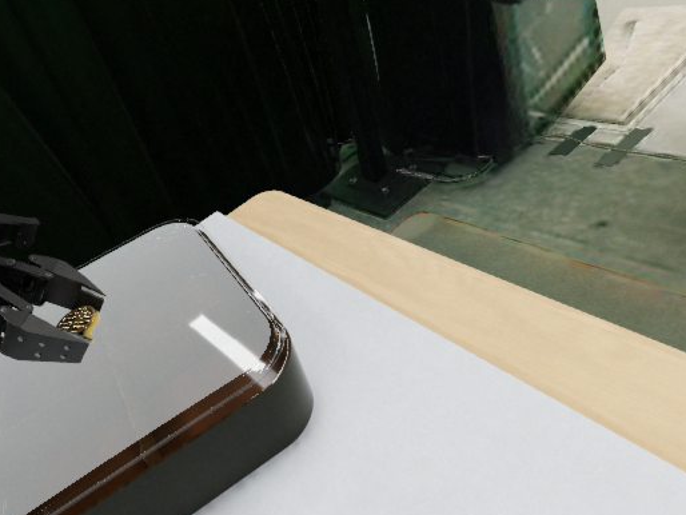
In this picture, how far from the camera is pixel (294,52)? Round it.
155 centimeters

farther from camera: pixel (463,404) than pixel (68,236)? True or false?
false

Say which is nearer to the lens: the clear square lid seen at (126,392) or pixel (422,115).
the clear square lid seen at (126,392)

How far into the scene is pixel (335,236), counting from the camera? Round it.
61 centimeters

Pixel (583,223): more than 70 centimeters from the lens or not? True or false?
true

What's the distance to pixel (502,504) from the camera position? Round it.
34 centimeters

